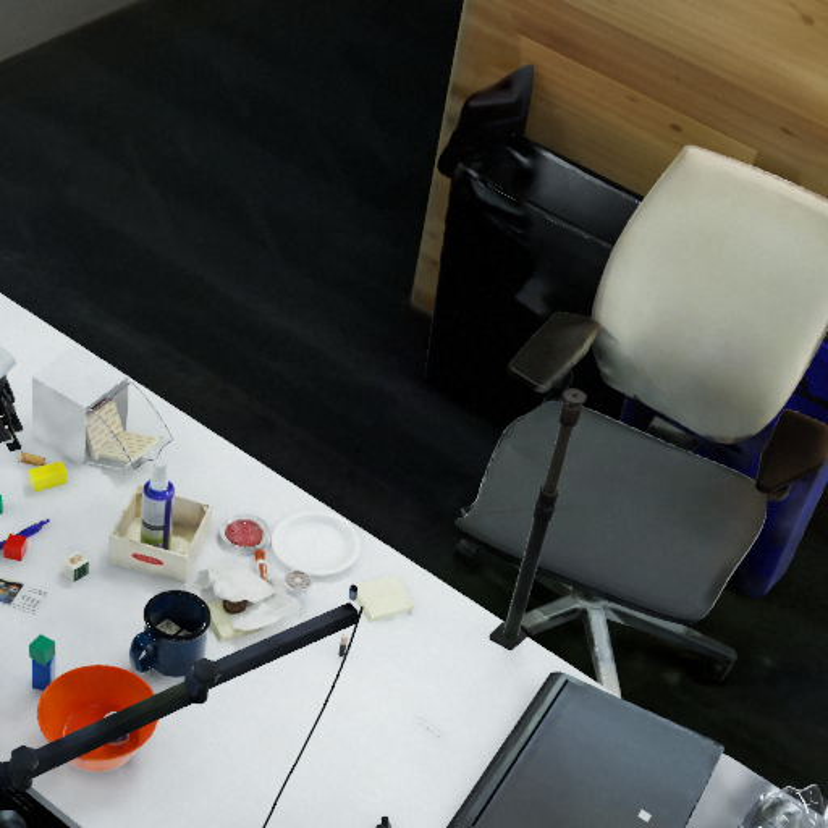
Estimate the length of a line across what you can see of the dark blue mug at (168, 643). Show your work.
Real size ~ 13.2 cm
Edges: (164, 675), (176, 590)
Size in the image = sqrt((176 - 164)**2 + (675 - 590)**2) = 86 px
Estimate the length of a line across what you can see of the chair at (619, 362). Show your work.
Real size ~ 43.6 cm
Edges: (557, 312), (719, 443)
Size in the image = sqrt((719 - 557)**2 + (443 - 312)**2) = 208 px
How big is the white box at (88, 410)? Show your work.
Real size ~ 25.1 cm
Edges: (32, 377), (160, 452)
Size in the image = sqrt((160 - 32)**2 + (452 - 377)**2) = 148 px
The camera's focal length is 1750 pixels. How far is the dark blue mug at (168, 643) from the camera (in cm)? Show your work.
Distance = focal length * real size / size in the image = 1750 * 13.2 / 86 = 268.6 cm
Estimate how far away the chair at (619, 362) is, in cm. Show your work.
Distance = focal length * real size / size in the image = 1750 * 43.6 / 208 = 366.8 cm
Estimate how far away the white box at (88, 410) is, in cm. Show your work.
Distance = focal length * real size / size in the image = 1750 * 25.1 / 148 = 296.8 cm
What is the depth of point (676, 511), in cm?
352.6
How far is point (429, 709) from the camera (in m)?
2.735
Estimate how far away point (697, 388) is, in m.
3.604
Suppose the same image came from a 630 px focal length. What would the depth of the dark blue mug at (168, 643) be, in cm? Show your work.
Distance = focal length * real size / size in the image = 630 * 13.2 / 86 = 96.7 cm
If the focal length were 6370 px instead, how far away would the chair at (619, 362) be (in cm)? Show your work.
Distance = focal length * real size / size in the image = 6370 * 43.6 / 208 = 1335.2 cm
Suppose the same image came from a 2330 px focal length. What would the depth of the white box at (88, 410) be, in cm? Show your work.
Distance = focal length * real size / size in the image = 2330 * 25.1 / 148 = 395.2 cm
